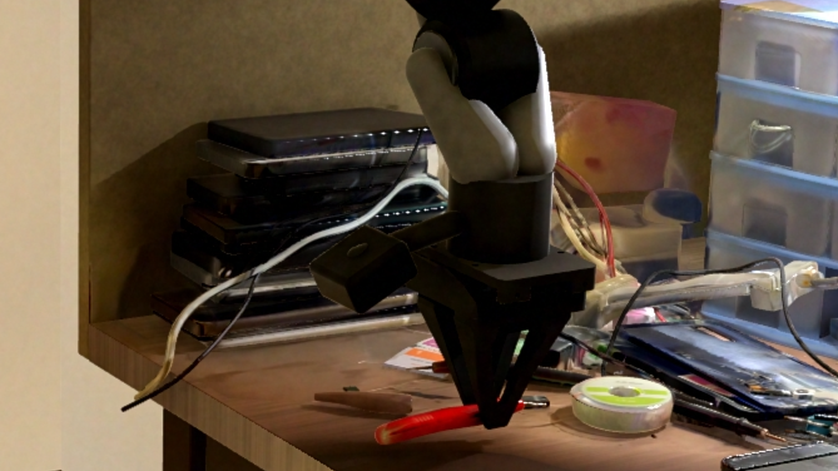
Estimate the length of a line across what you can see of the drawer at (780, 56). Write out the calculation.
Physical span ~ 4.1 cm
Edge pixels: (776, 83), (788, 20)
Apparent span = sqrt((788 - 776)**2 + (83 - 20)**2) = 64 px
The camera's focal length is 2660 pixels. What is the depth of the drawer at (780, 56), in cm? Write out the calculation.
Distance from the camera = focal length * physical span / apparent span = 2660 * 4.1 / 64 = 170.4 cm
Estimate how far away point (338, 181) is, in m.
1.666
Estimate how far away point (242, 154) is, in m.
1.637
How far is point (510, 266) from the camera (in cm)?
142.9
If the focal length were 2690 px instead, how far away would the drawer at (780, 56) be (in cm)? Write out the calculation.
Distance from the camera = focal length * physical span / apparent span = 2690 * 4.1 / 64 = 172.3 cm
